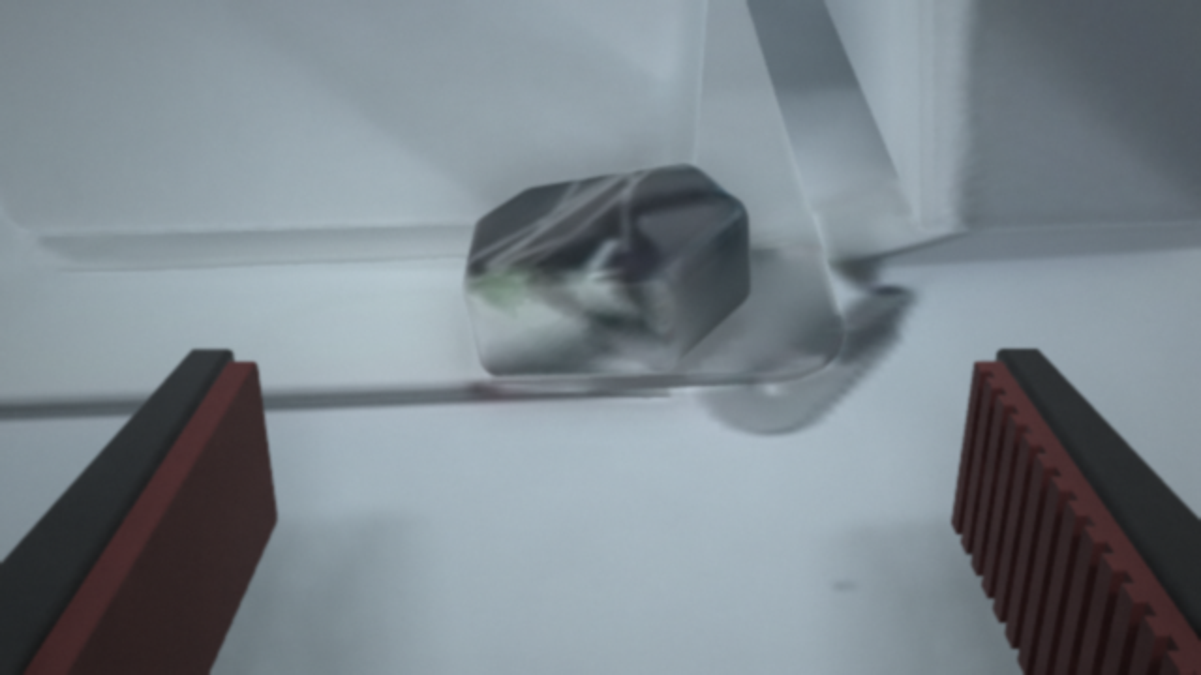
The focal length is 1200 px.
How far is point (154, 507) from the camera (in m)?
0.105
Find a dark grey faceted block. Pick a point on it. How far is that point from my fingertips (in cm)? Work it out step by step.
Where the fingertips would meet: pixel (613, 400), depth ≈ 14.7 cm
Dark grey faceted block: pixel (597, 293), depth ≈ 17.8 cm
Ahead = object depth − fingertip depth = 17.8 − 14.7 = 3.1 cm
Right of the fingertips ≈ -0.2 cm
Down from the fingertips ≈ -1.4 cm
Straight-line distance = √(ahead² + right² + down²) = √(3.1² + (-0.2)² + (-1.4)²) = 3.4 cm
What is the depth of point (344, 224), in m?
0.208
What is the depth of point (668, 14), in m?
0.188
